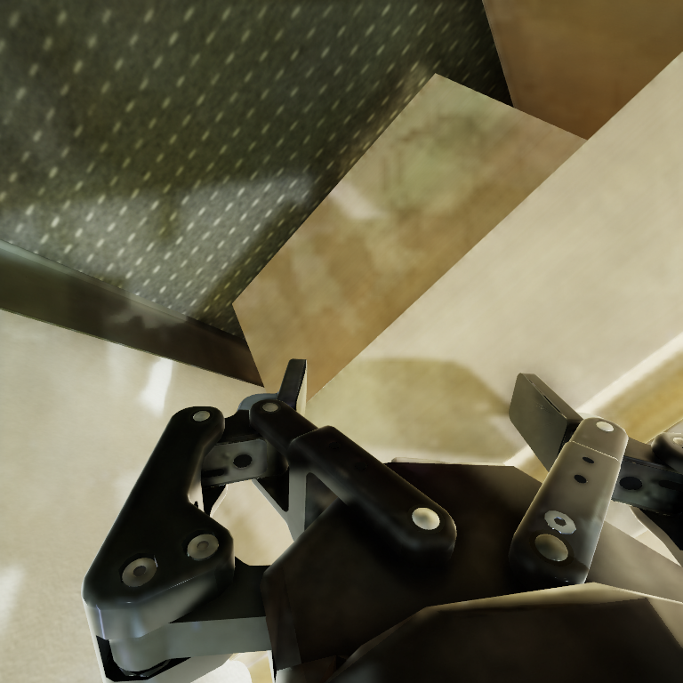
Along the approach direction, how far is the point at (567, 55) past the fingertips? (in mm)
309mm
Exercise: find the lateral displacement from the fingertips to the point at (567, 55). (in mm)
right 194mm
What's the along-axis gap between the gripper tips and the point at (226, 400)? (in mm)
329mm
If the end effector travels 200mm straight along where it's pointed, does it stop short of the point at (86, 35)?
yes
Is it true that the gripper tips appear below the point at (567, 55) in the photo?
yes
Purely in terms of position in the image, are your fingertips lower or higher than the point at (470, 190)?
lower
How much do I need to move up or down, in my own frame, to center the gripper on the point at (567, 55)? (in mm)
up 205mm
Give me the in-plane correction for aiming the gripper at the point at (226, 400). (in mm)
left 201mm / down 204mm
